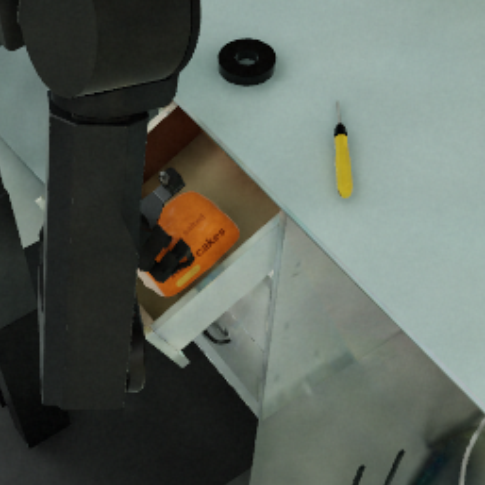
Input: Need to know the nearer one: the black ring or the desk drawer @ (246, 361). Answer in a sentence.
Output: When the black ring and the desk drawer @ (246, 361) are compared by distance to the camera, the closer is the black ring.
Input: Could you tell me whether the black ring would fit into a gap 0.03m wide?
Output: nope
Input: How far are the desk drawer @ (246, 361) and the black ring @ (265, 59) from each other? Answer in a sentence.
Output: Between the desk drawer @ (246, 361) and the black ring @ (265, 59), the distance is 0.61m.
